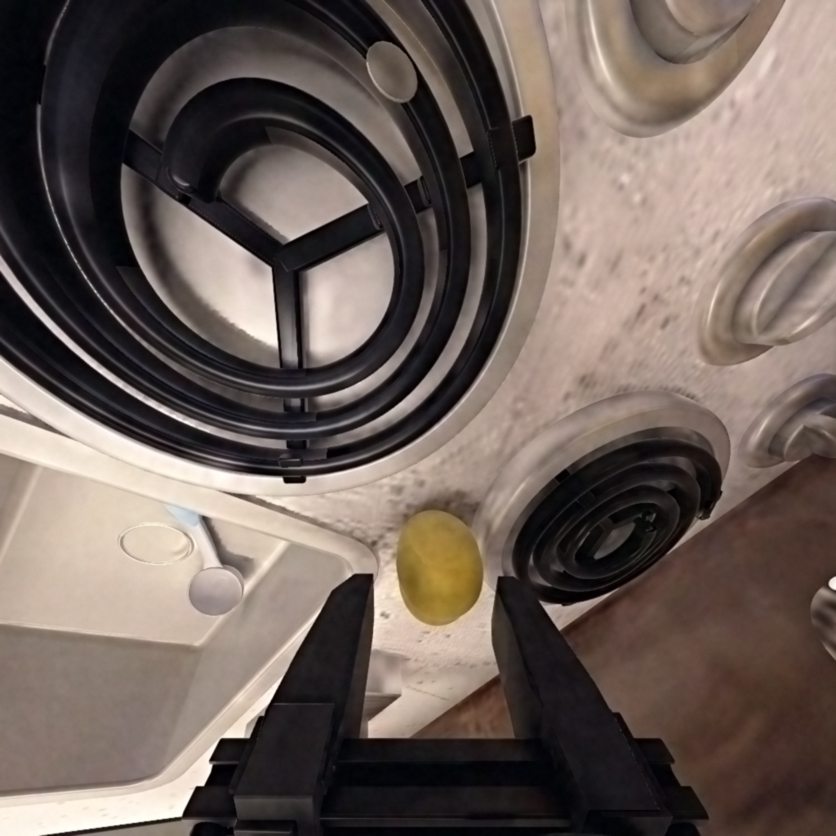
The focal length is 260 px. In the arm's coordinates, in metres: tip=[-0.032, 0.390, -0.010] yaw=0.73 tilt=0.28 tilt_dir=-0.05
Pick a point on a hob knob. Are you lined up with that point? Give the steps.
Hob knob: pixel (793, 309)
Going straight down, the gripper lands at: (418, 538)
Error right in the picture ≈ 0.122 m
Error up in the picture ≈ 0.095 m
Picture right, in the arm's axes = (cos(yaw), sin(yaw)) = (cos(0.73), sin(0.73)) = (0.745, 0.667)
Picture up, in the arm's axes = (-sin(yaw), cos(yaw)) = (-0.667, 0.745)
Move = error right × picture right + error up × picture up = 0.122 × (0.745, 0.667) + 0.095 × (-0.667, 0.745) = (0.028, 0.152) m
New position = tip + move = (-0.032, 0.390) + (0.028, 0.152) = (-0.004, 0.542) m
Length of the move = √(0.028² + 0.152²) = 0.155 m
Lined up (within 0.02 m)? 0.155 ≥ 0.02, so no
